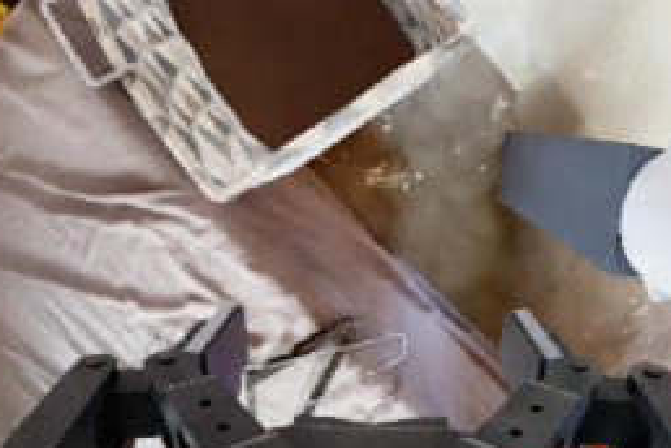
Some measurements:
What's the planar correction from the current tool axis to the surface at (321, 71)?
Options: right 6.8 centimeters / down 13.6 centimeters | right 6.8 centimeters / up 13.6 centimeters | left 6.8 centimeters / down 13.6 centimeters | left 6.8 centimeters / up 13.6 centimeters
Answer: left 6.8 centimeters / up 13.6 centimeters
Looking down the gripper's axis, how far ahead of the tips is the surface at (321, 71)?
Options: 13.2 centimeters | 27.9 centimeters | 19.2 centimeters | 40.5 centimeters
Answer: 40.5 centimeters
